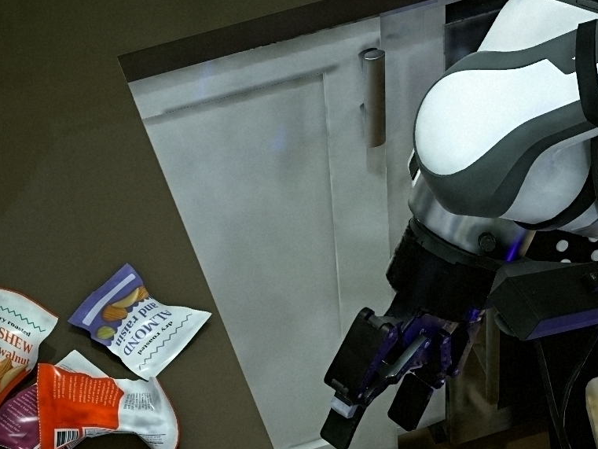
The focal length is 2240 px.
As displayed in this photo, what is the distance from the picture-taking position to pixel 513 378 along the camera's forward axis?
2739 mm

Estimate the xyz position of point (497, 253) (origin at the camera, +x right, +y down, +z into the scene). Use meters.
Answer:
(0.132, 0.019, 1.495)

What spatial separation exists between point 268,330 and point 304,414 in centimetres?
17.8

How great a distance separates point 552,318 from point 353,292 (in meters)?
1.011

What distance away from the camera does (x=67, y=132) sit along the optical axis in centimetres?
200.2

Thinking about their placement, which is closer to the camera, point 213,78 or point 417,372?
point 417,372

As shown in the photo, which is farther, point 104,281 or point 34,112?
point 34,112

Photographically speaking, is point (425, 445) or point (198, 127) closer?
point (198, 127)

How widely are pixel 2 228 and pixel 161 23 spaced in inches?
10.77

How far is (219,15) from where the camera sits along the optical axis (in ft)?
6.851

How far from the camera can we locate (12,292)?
1819 millimetres

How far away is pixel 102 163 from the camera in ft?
6.486

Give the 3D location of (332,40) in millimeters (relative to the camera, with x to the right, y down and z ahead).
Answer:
(32, -177, 2162)

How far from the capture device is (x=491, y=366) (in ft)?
8.527

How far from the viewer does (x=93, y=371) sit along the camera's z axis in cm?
182.7

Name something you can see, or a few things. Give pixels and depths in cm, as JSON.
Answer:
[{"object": "purple white sachet", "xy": [133, 338], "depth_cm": 182.5}]

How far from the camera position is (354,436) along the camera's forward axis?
2667mm

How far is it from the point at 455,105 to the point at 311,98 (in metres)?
0.879
